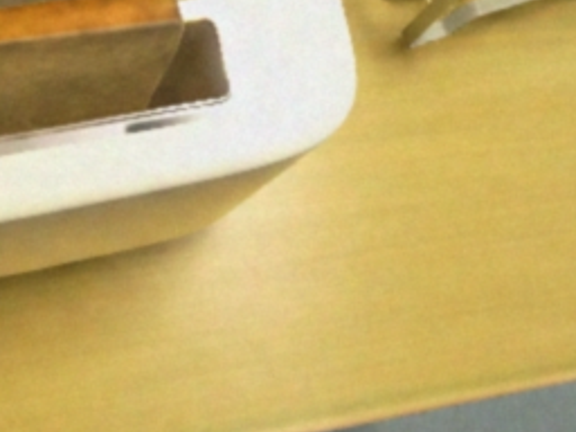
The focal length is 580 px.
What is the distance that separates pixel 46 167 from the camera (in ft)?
0.65

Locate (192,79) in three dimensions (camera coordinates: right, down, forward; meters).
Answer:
(-0.046, -0.060, 0.270)

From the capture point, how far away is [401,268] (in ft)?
1.47

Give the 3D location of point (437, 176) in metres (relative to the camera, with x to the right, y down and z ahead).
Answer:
(0.102, -0.024, 0.474)

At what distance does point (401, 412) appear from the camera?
425 mm

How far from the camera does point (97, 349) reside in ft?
1.14

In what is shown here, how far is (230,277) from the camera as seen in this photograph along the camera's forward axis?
0.39 metres

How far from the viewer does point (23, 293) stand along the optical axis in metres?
0.34

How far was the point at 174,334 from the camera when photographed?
37.0 centimetres

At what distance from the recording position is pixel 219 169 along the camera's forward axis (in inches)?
9.01

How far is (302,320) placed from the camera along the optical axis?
409 millimetres

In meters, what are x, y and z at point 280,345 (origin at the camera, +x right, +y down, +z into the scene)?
(-0.008, 0.090, 0.398)
